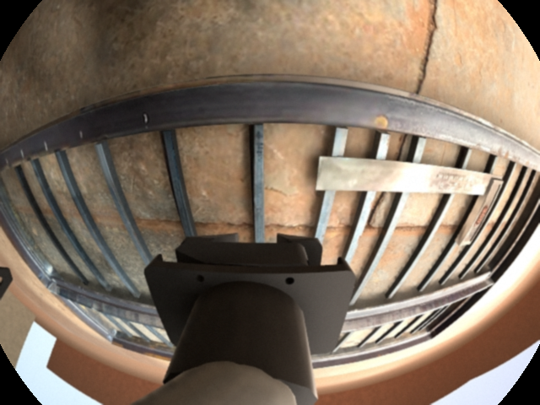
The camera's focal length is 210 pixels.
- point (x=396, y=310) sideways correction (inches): right 10
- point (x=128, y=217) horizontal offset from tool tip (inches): left 6
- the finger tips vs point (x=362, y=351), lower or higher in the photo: higher
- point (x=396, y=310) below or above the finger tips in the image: below
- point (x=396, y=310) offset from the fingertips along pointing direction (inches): 3
